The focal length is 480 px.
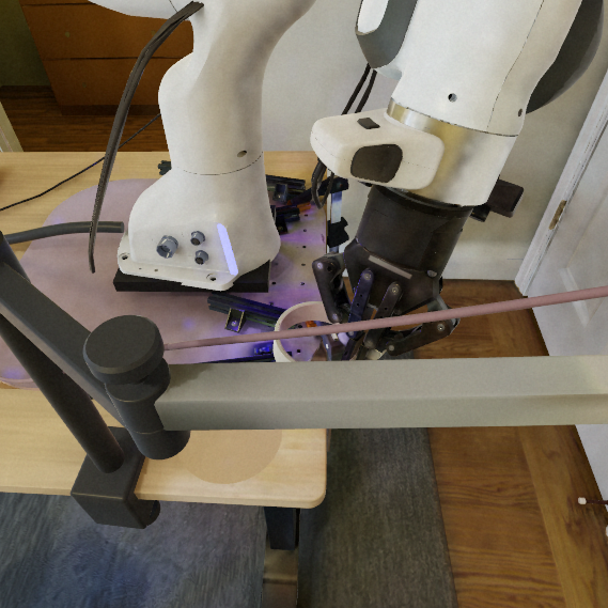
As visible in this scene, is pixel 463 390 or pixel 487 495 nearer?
pixel 463 390

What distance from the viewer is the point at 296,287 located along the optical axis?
670 mm

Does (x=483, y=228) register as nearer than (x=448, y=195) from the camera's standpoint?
No

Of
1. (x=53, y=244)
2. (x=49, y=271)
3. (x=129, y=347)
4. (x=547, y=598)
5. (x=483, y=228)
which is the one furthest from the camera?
(x=483, y=228)

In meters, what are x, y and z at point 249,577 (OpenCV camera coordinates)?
(-0.131, 0.655, 1.119)

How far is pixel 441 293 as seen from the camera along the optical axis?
1.797 meters

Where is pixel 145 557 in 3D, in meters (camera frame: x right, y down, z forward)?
(-0.392, 0.627, 1.146)

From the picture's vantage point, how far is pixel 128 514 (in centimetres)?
47.9

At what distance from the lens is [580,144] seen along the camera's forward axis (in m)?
1.428

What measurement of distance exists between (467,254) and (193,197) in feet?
4.598

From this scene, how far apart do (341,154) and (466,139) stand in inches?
2.99

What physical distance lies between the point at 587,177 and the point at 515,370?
1.452 meters

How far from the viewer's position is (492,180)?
1.077 ft

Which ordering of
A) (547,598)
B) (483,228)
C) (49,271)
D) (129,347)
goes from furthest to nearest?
(483,228)
(547,598)
(49,271)
(129,347)

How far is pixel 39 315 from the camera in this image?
0.252 meters

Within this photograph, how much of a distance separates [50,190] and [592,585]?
1.440 m

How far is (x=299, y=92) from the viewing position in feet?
4.508

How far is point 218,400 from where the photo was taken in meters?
0.189

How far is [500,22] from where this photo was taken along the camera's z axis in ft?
0.891

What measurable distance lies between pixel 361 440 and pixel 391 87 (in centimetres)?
98.6

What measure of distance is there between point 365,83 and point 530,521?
4.022ft

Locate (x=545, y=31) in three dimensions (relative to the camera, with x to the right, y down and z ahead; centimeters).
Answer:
(13.1, -14.8, 27.7)
